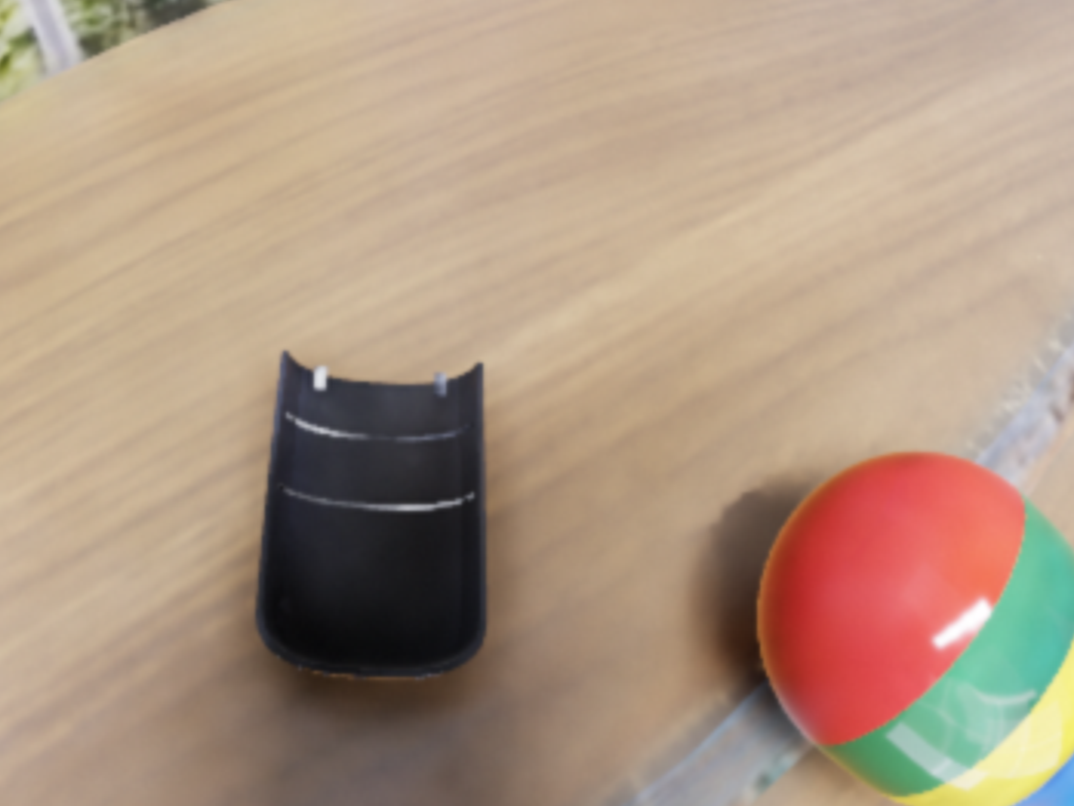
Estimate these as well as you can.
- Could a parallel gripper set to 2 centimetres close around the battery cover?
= no
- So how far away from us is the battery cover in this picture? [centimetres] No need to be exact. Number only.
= 17
